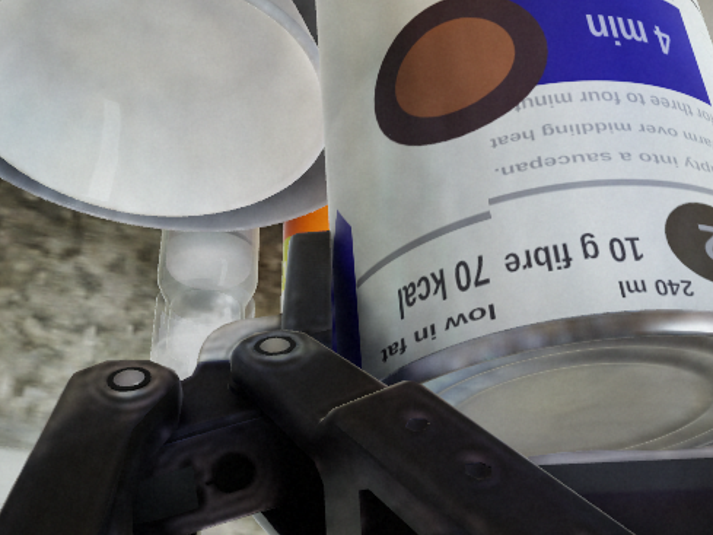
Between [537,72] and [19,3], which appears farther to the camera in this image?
[19,3]

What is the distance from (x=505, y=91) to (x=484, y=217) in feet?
0.069

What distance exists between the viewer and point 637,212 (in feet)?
0.400

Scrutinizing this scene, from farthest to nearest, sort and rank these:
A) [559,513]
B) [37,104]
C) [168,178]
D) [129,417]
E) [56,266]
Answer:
[56,266] → [168,178] → [37,104] → [129,417] → [559,513]

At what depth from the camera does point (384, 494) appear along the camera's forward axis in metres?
0.090

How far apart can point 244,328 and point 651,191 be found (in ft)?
0.194

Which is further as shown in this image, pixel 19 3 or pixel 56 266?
pixel 56 266

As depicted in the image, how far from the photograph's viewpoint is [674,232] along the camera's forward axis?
4.77 inches

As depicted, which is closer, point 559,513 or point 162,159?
point 559,513

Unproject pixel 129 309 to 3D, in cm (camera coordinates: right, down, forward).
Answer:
(-10.1, 1.9, 40.8)

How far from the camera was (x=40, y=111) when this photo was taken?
1.129 ft

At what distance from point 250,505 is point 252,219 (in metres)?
0.264

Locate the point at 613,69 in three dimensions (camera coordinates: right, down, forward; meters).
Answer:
(0.037, -0.029, 0.135)

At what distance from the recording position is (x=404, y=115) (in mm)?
141

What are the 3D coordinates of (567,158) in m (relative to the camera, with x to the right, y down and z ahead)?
(0.029, -0.015, 0.126)

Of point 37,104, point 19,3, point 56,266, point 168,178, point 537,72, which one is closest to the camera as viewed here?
point 537,72

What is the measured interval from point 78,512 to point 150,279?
33.7cm

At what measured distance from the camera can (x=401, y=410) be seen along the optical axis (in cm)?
9.5

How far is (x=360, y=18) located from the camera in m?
0.159

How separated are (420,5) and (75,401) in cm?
8.4

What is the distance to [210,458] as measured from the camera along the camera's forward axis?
0.369 feet

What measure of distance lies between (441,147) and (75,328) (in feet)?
0.972

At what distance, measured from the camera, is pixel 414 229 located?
13.2 cm
